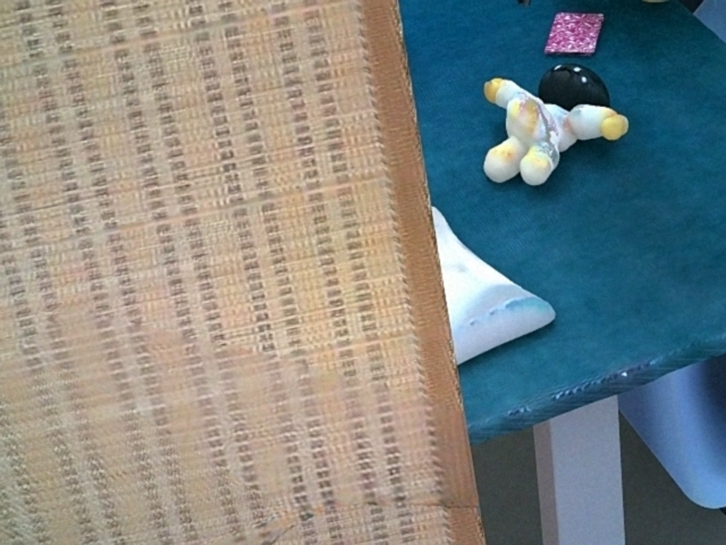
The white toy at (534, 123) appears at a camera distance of 7 ft.
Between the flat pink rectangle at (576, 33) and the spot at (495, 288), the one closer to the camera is the spot at (495, 288).
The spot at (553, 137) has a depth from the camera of 7 ft.
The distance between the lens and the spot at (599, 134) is 7 ft.
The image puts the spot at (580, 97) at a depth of 7 ft.
